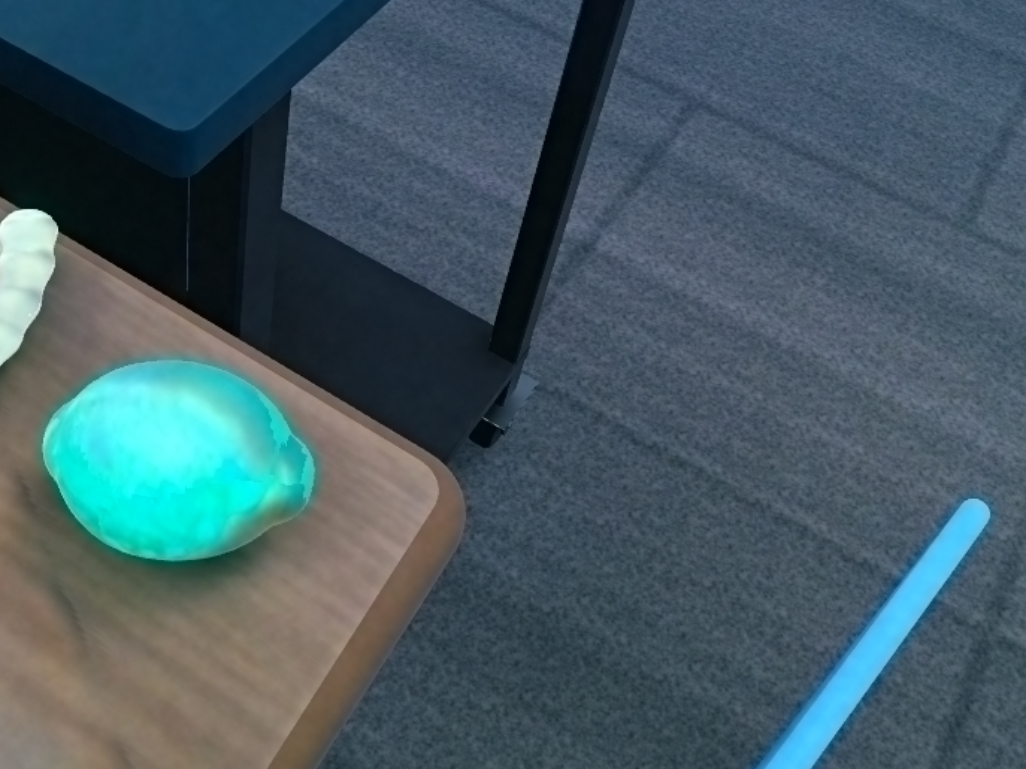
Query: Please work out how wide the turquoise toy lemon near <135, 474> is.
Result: Around 5.0 cm, I'd say.
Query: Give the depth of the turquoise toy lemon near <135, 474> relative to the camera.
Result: Estimated at 29.7 cm.
